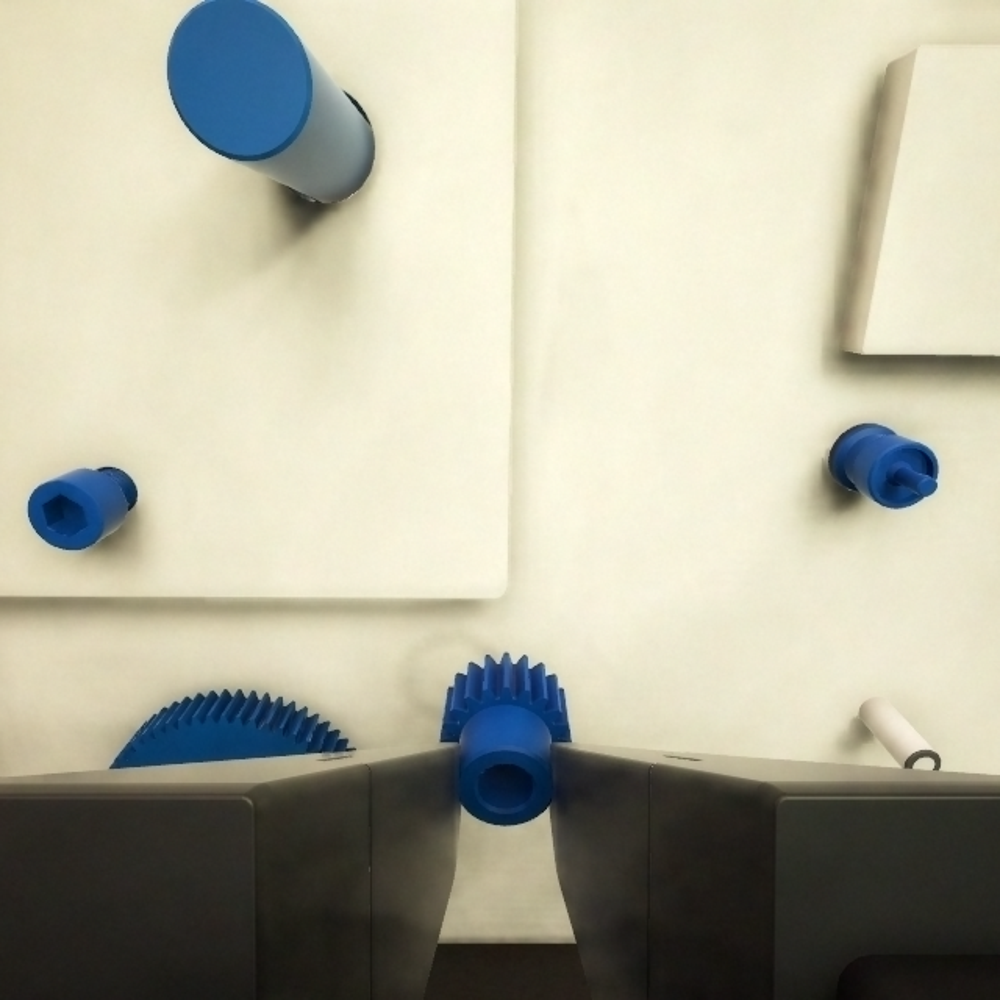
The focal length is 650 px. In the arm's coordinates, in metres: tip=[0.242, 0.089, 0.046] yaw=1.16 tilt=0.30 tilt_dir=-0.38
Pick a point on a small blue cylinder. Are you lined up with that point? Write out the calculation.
Small blue cylinder: at (67, 499)
Spot straight below the gripper: (507, 628)
Offset right in the image ≈ -0.078 m
Offset up in the image ≈ 0.039 m
Image right, in the arm's axes = (cos(yaw), sin(yaw)) = (cos(1.16), sin(1.16)) = (0.399, 0.917)
Image up, in the arm's axes = (-sin(yaw), cos(yaw)) = (-0.917, 0.399)
Move = offset right × image right + offset up × image up = -0.078 × (0.399, 0.917) + 0.039 × (-0.917, 0.399) = (-0.067, -0.056) m
Target = tip + move = (0.242, 0.089) + (-0.067, -0.056) = (0.175, 0.033) m
Distance to move = √((-0.067)² + (-0.056)²) = 0.087 m
Lined up (within 0.02 m)? 0.087 ≥ 0.02, so no
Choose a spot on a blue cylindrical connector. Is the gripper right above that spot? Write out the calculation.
Blue cylindrical connector: at (911, 469)
Spot straight below the gripper: (507, 628)
Offset right in the image ≈ 0.076 m
Offset up in the image ≈ 0.042 m
Image right, in the arm's axes = (cos(yaw), sin(yaw)) = (cos(1.16), sin(1.16)) = (0.399, 0.917)
Image up, in the arm's axes = (-sin(yaw), cos(yaw)) = (-0.917, 0.399)
Move = offset right × image right + offset up × image up = 0.076 × (0.399, 0.917) + 0.042 × (-0.917, 0.399) = (-0.008, 0.086) m
Target = tip + move = (0.242, 0.089) + (-0.008, 0.086) = (0.234, 0.175) m
Distance to move = √((-0.008)² + 0.086²) = 0.086 m
Lined up (within 0.02 m)? 0.086 ≥ 0.02, so no
